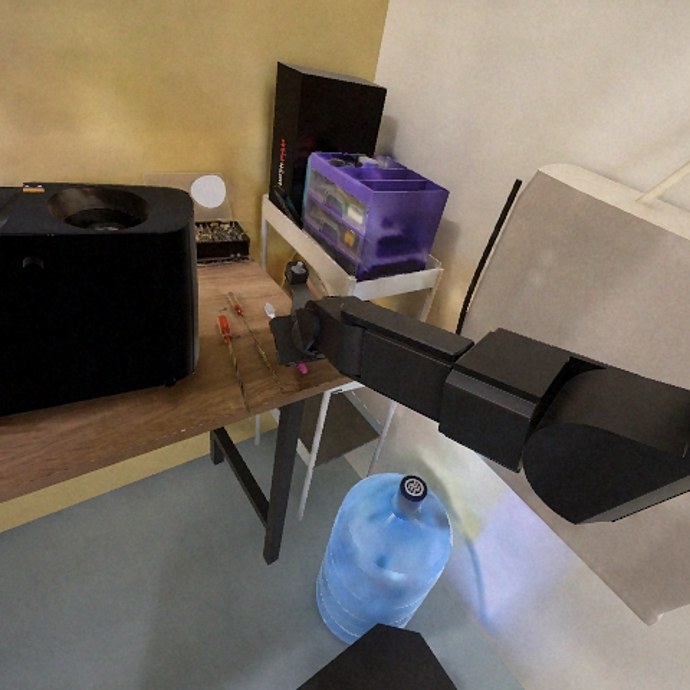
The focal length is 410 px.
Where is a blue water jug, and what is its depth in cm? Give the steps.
Position in the image: (381, 584)
Edge pixels: (330, 536), (432, 587)
Size in pixels = sqrt((432 - 330)^2 + (587 - 536)^2) = 114 px
Actual size ≈ 23.3 cm
Depth = focal length * actual size / size in pixels = 410 * 23.3 / 114 = 83.8 cm
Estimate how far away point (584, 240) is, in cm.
48.1
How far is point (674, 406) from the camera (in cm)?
30.0
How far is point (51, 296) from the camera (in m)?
0.40
